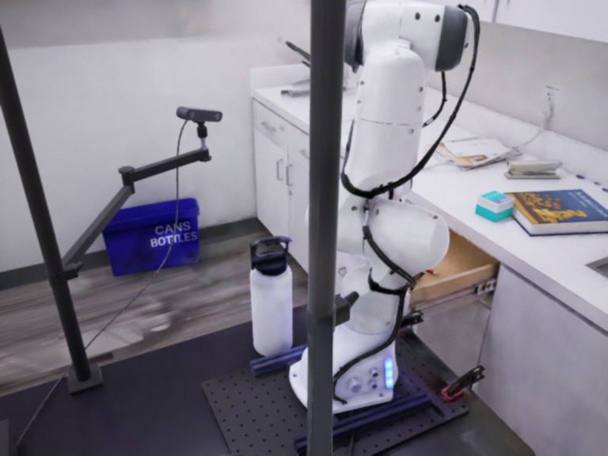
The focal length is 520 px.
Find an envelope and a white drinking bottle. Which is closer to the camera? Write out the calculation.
Envelope: at (475, 146), depth ≈ 192.6 cm
White drinking bottle: at (279, 336), depth ≈ 113.3 cm
Comparison: 113.3 < 192.6
Closer to the camera: white drinking bottle
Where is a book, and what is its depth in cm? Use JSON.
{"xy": [583, 218], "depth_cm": 139.4}
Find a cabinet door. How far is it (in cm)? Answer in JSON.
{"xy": [272, 207], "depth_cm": 283.1}
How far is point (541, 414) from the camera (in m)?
1.344
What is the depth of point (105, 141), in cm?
254.8
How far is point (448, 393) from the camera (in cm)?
104.5
